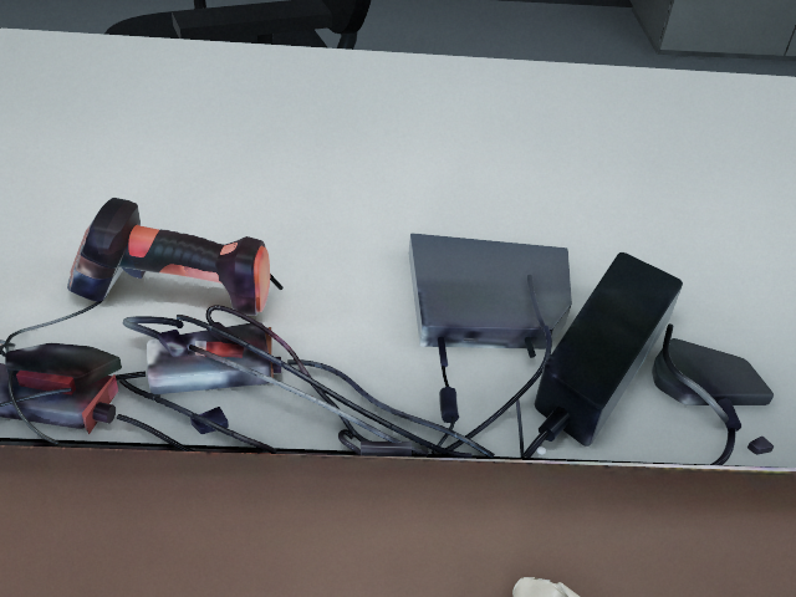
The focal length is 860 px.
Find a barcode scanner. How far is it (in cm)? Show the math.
Position in the image: (122, 245)
Endpoints: (80, 241), (267, 297)
Apparent span = sqrt((267 - 80)^2 + (297 - 241)^2) = 195 px
True span: about 17.7 cm
Depth = focal length * true span / apparent span = 860 * 17.7 / 195 = 78.1 cm
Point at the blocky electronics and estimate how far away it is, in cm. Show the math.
Position in the image: (56, 409)
Endpoints: (49, 423), (66, 344)
Apparent span = sqrt((66 - 49)^2 + (423 - 344)^2) = 81 px
True span: about 7.1 cm
Depth = focal length * true span / apparent span = 860 * 7.1 / 81 = 75.4 cm
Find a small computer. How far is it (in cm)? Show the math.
Position in the image: (464, 302)
Endpoints: (412, 289), (570, 293)
Apparent span = sqrt((570 - 412)^2 + (293 - 289)^2) = 158 px
True span: about 15.9 cm
Depth = focal length * true span / apparent span = 860 * 15.9 / 158 = 86.5 cm
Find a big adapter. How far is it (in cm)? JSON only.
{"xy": [644, 304], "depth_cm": 82.1}
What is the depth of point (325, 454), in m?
0.734
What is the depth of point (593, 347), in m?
0.771
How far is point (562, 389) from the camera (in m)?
0.740
